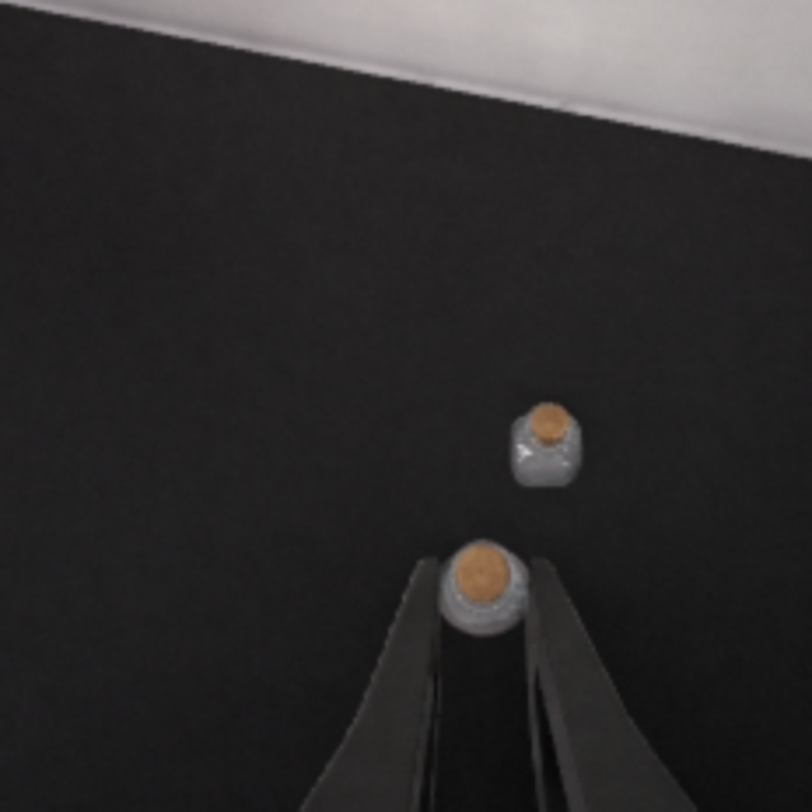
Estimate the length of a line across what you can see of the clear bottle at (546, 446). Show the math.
Physical size ≈ 1.5 cm
Endpoints: (511, 446), (580, 446)
Size in pixels = 580 - 511 = 69 px
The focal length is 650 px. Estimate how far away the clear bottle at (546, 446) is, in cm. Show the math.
Depth = focal length * physical size / size in pixels = 650 * 1.5 / 69 = 14.1 cm
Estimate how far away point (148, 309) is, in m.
0.187
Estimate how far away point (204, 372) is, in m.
0.176
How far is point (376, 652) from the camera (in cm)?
14.1
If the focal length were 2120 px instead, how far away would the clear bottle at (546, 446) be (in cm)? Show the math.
Depth = focal length * physical size / size in pixels = 2120 * 1.5 / 69 = 46.1 cm
